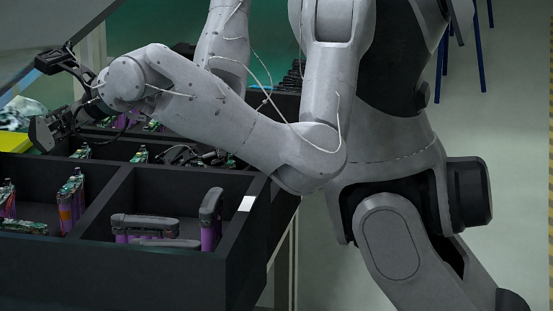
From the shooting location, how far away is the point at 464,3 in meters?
2.468

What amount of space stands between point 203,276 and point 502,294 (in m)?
0.863

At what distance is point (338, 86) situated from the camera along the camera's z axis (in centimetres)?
216.2

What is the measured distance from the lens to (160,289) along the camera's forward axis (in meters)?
2.155

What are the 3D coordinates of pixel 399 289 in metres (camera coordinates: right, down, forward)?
(0.247, 0.268, 2.575)

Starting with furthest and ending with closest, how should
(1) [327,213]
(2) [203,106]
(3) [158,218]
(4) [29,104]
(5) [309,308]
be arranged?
1. (1) [327,213]
2. (5) [309,308]
3. (4) [29,104]
4. (3) [158,218]
5. (2) [203,106]

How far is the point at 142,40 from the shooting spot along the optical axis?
3.951 meters

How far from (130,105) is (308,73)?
310mm

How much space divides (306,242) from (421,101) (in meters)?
1.814

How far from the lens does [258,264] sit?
95.68 inches

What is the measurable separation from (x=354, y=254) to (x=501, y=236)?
0.525 meters

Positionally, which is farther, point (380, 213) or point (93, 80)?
point (380, 213)

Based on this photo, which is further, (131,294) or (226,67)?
(226,67)

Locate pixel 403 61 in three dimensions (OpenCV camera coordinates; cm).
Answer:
(23.9, -17.7, 241.3)

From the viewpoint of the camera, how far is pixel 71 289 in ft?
7.200

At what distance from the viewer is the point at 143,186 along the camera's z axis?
8.137ft

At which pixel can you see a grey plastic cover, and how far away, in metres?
(210, 199), 2.333 metres

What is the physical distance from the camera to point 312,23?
221.7cm
